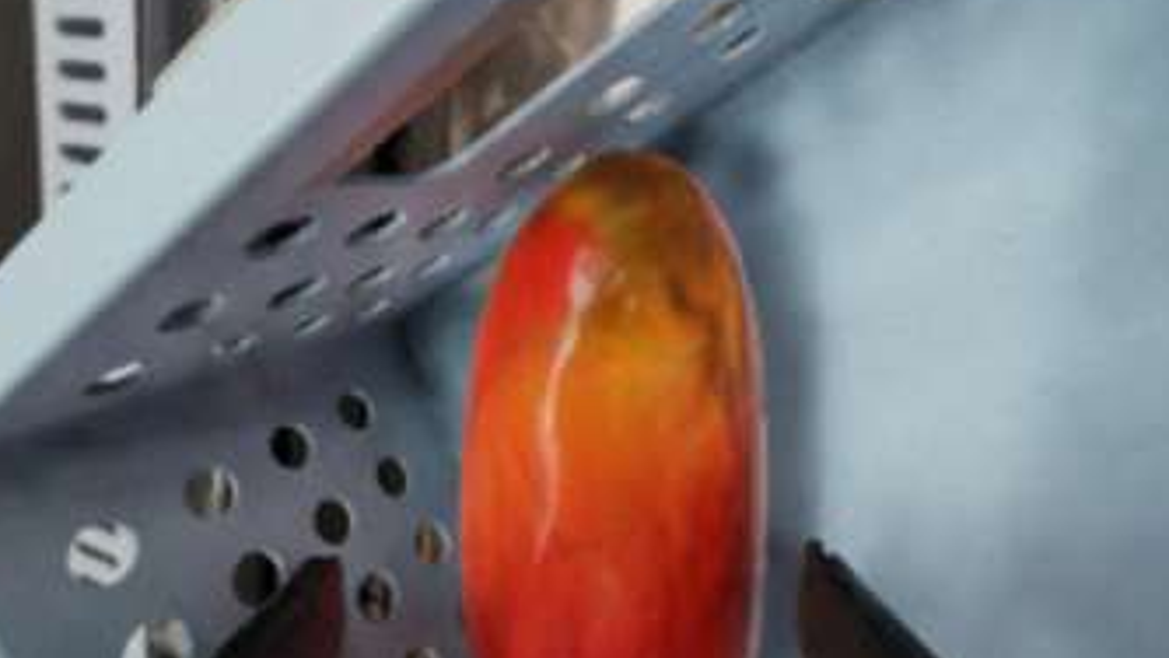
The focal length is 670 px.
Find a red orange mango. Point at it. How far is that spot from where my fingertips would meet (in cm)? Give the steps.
Where the fingertips would meet: at (559, 584), depth ≈ 9.4 cm
Red orange mango: at (596, 537), depth ≈ 8.7 cm
Forward = object depth − fingertip depth = 8.7 − 9.4 = -0.7 cm
Right of the fingertips ≈ 0.5 cm
Down from the fingertips ≈ -1.0 cm
Distance = √(forward² + right² + down²) = √((-0.7)² + 0.5² + (-1.0)²) = 1.3 cm
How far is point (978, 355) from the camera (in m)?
0.11
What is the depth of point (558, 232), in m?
0.09
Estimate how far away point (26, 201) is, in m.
0.19
